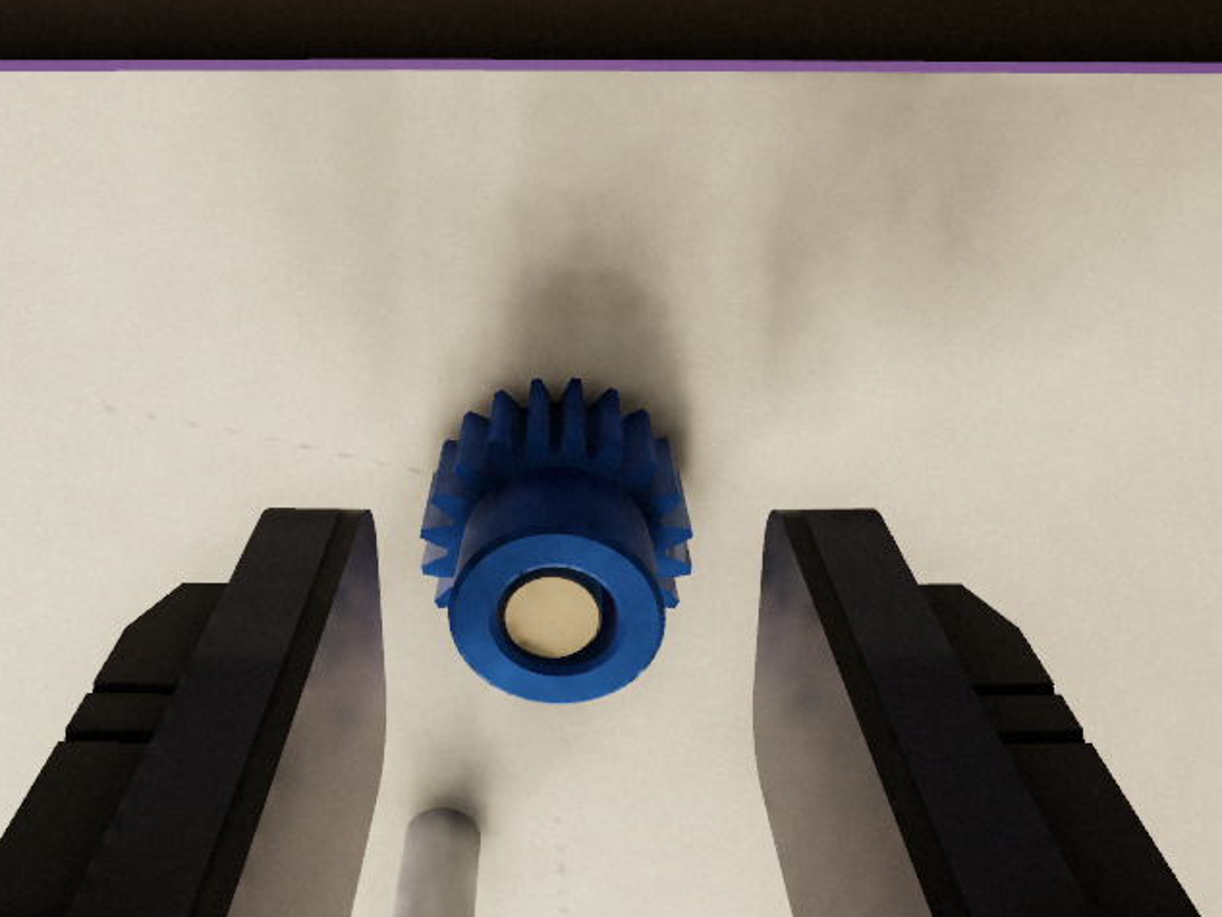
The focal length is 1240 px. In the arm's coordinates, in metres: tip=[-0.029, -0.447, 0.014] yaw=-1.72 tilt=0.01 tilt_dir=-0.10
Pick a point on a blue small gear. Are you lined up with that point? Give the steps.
Blue small gear: pixel (597, 524)
Where the gripper would land: (569, 594)
Error right in the image ≈ 0.002 m
Error up in the image ≈ 0.006 m
Image right, in the arm's axes = (cos(yaw), sin(yaw)) = (cos(-1.72), sin(-1.72)) = (-0.149, -0.989)
Image up, in the arm's axes = (-sin(yaw), cos(yaw)) = (0.989, -0.149)
Move = error right × image right + error up × image up = 0.002 × (-0.149, -0.989) + 0.006 × (0.989, -0.149) = (0.006, -0.003) m
New position = tip + move = (-0.029, -0.447) + (0.006, -0.003) = (-0.023, -0.450) m
Length of the move = √(0.006² + (-0.003)²) = 0.007 m
Lined up (within 0.02 m)? 0.007 < 0.02, so yes
